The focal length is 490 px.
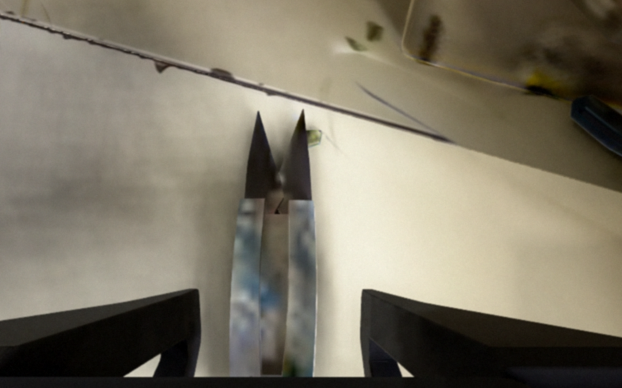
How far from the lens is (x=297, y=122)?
0.603 ft

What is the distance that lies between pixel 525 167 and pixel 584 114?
2.7 cm

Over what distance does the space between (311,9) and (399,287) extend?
13.3cm

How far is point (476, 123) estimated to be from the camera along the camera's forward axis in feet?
0.605

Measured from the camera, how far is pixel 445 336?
62 millimetres

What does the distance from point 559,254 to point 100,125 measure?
0.164 metres

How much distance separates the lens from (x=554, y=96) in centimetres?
19.0

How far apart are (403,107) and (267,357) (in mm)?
106

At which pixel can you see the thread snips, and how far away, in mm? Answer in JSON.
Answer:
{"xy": [266, 305], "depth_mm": 137}

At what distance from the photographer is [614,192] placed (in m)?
0.170

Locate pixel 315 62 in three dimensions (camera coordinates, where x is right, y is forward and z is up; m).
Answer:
(0.002, 0.200, 0.054)

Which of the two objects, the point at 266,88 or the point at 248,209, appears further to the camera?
the point at 266,88

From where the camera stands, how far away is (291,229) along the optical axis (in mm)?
148

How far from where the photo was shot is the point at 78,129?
0.180 meters

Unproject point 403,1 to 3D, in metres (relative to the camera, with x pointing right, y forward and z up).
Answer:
(0.042, 0.222, 0.088)

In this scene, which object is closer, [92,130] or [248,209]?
[248,209]

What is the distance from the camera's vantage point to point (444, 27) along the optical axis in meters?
0.185
